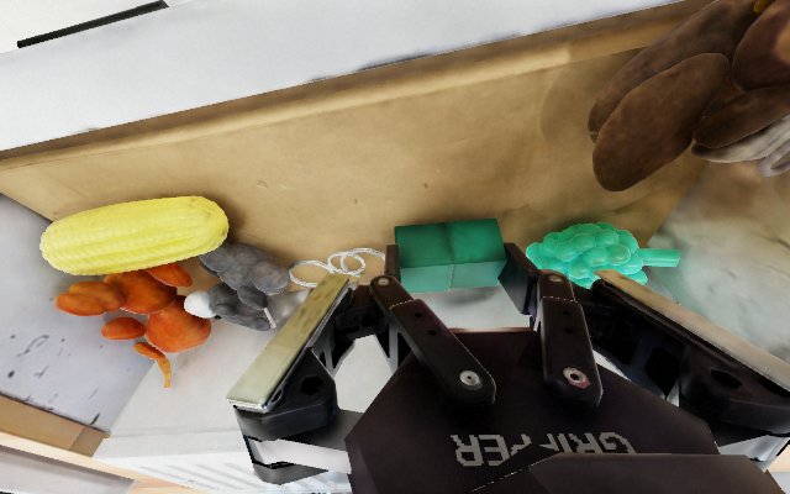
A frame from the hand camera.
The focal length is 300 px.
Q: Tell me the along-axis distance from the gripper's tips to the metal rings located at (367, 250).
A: 1.5 cm
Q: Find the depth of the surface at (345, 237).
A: 17.7 cm
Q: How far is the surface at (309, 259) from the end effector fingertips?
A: 8.9 cm
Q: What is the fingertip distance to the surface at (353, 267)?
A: 7.0 cm
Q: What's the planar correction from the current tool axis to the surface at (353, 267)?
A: left by 5.9 cm, down by 2.5 cm
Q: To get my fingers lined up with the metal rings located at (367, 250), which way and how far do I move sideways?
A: left by 4.7 cm
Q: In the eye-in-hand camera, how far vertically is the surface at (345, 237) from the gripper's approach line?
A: up by 0.5 cm
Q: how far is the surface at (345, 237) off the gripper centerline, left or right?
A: left by 6.0 cm
